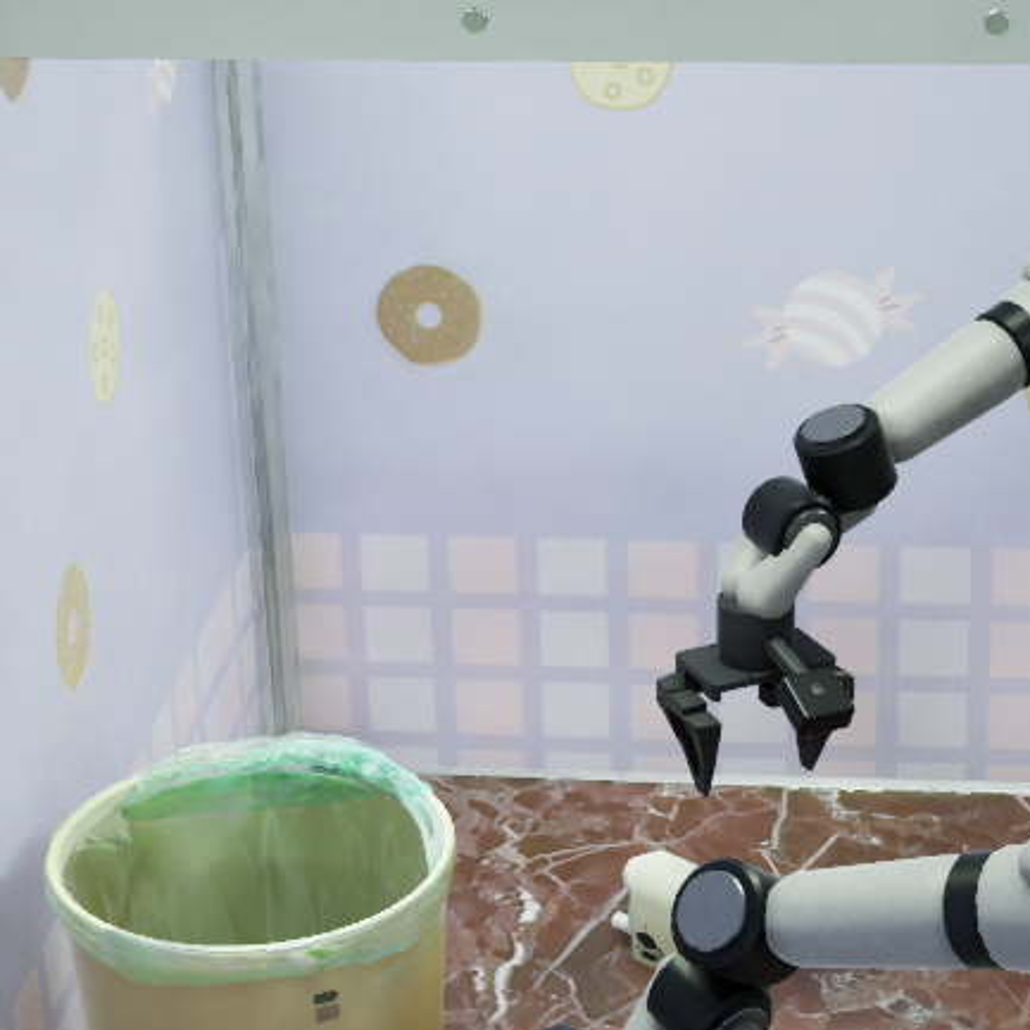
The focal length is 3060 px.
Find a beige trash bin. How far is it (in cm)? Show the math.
Pixel: (277, 1005)
Opposite edges: (74, 974), (444, 974)
Apparent size = 444 − 74 = 370 px
Real size ≈ 23.1 cm
Depth = focal length × real size ÷ apparent size = 3060 × 23.1 ÷ 370 = 191.0 cm
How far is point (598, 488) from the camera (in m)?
2.591
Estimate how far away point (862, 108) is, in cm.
243.1
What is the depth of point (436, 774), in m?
2.622
